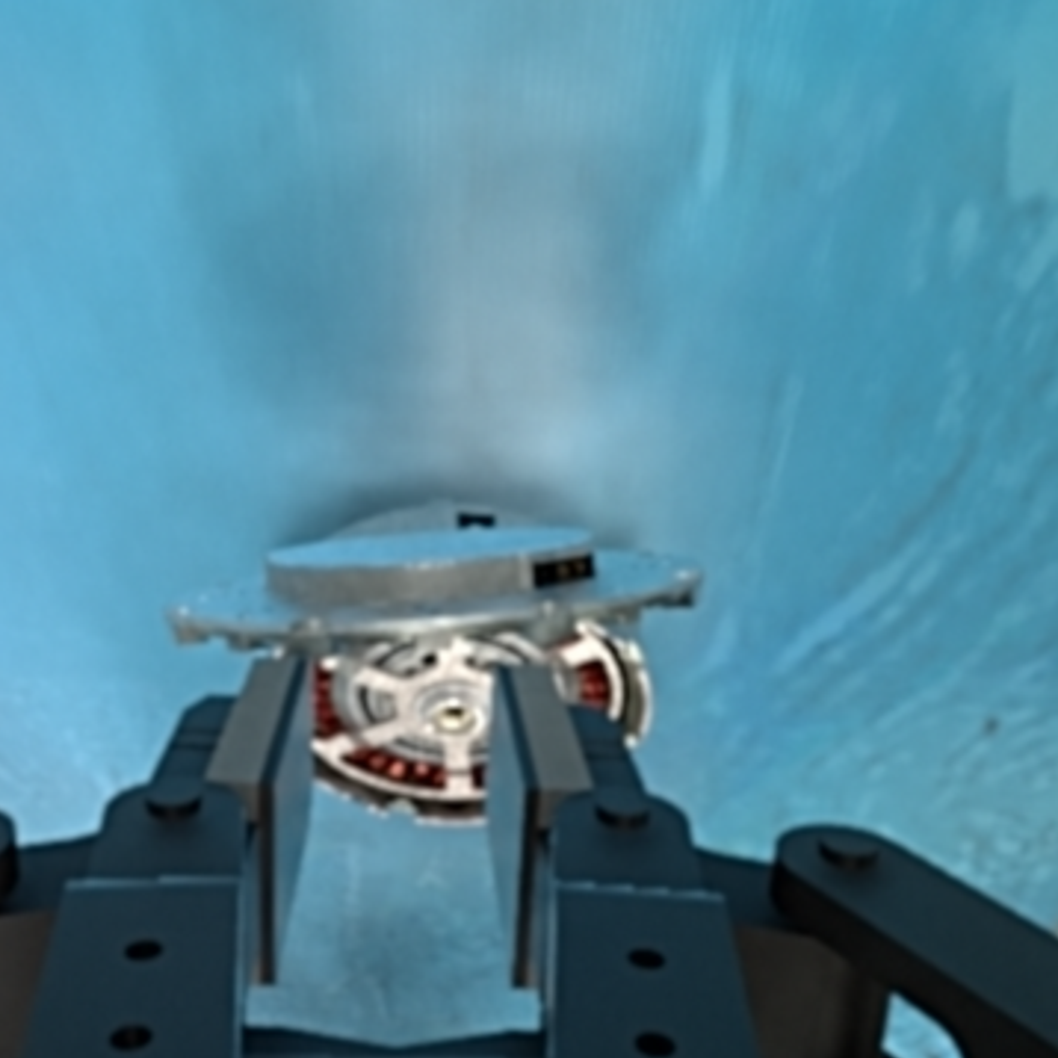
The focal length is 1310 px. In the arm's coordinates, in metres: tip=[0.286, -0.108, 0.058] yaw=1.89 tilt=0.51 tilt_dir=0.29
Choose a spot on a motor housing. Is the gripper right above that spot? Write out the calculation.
Motor housing: pixel (400, 607)
Spot straight below the gripper: (427, 148)
Error right in the picture ≈ -0.001 m
Error up in the picture ≈ -0.025 m
Picture right, in the arm's axes = (cos(yaw), sin(yaw)) = (cos(1.89), sin(1.89)) = (-0.314, 0.949)
Picture up, in the arm's axes = (-sin(yaw), cos(yaw)) = (-0.949, -0.314)
Move = error right × picture right + error up × picture up = -0.001 × (-0.314, 0.949) + (-0.025) × (-0.949, -0.314) = (0.024, 0.007) m
New position = tip + move = (0.286, -0.108) + (0.024, 0.007) = (0.310, -0.101) m
Length of the move = √(0.024² + 0.007²) = 0.025 m
Lined up (within 0.02 m)? 0.025 ≥ 0.02, so no
